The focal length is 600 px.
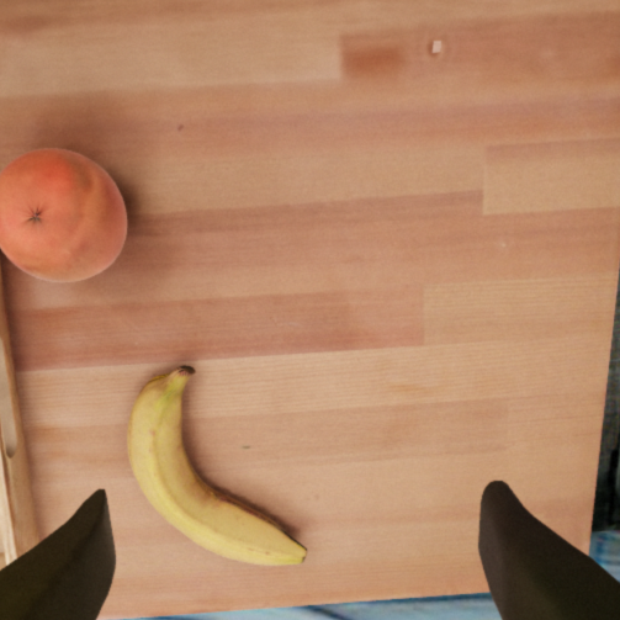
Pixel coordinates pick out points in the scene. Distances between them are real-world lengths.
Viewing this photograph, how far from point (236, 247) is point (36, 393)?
6.89 inches

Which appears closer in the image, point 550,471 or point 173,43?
point 173,43

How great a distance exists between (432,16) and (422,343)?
0.678ft

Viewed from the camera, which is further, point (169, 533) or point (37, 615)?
point (169, 533)

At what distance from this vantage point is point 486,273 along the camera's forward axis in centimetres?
40.5

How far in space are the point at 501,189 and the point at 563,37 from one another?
0.095 m

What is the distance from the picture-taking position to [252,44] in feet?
1.170

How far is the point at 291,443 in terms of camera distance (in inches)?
17.19

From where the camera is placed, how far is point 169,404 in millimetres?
394

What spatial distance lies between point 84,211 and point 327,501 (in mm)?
273

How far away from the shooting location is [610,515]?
3.444ft

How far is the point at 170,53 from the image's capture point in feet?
1.168

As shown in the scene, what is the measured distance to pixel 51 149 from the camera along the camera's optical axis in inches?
13.00

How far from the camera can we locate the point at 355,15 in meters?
0.354

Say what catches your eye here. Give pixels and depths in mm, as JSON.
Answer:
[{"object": "large reddish-orange fruit", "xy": [32, 218], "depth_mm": 308}, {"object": "banana", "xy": [176, 481], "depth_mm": 401}]

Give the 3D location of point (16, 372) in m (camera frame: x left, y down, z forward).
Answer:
(0.202, 0.043, 0.411)

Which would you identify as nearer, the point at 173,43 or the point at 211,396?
the point at 173,43

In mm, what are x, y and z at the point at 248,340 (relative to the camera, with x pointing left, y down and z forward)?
(42, 21, 412)
